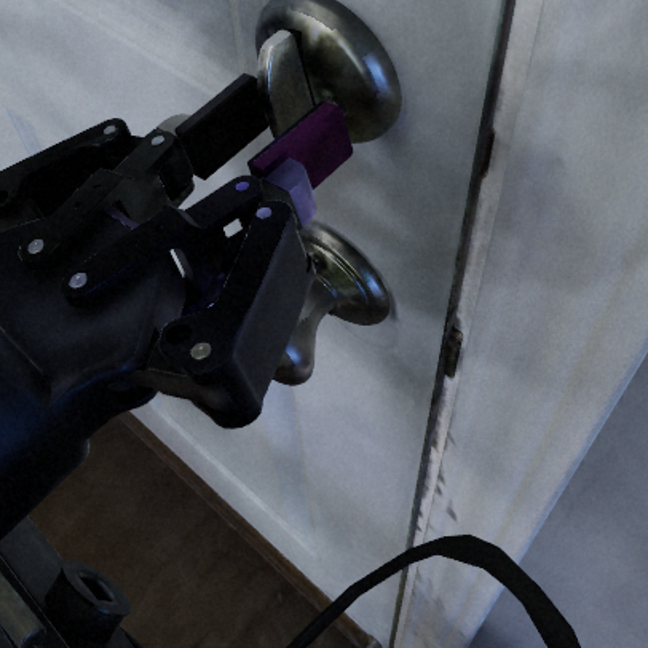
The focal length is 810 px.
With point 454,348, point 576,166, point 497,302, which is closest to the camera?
point 576,166

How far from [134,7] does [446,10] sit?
0.643ft

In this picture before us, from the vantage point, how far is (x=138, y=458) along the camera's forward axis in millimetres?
1355

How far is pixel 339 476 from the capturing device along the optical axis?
694mm

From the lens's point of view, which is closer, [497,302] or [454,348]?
[497,302]

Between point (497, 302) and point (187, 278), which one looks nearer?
point (187, 278)

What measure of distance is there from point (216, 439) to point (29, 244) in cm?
74.2

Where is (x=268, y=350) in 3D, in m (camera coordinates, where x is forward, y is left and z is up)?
(0.223, 0.015, -0.007)

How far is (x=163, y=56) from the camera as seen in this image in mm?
371

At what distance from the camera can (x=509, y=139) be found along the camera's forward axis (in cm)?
25.6

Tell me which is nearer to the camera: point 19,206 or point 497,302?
point 19,206

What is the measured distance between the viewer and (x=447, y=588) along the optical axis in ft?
2.042

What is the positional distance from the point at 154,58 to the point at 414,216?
15.2 cm

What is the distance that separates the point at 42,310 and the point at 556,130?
150 mm

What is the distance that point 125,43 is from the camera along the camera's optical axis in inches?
15.10

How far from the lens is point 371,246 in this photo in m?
0.369

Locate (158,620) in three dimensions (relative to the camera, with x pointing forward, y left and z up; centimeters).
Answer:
(123.9, 24.6, -43.0)

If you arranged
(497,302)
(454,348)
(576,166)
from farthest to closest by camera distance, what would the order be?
1. (454,348)
2. (497,302)
3. (576,166)

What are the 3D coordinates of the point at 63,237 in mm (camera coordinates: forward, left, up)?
(239, 79, 26)

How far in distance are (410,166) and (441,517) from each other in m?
0.286

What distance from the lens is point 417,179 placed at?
306 mm

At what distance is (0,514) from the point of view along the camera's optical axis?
21.1 cm

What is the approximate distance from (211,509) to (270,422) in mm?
629
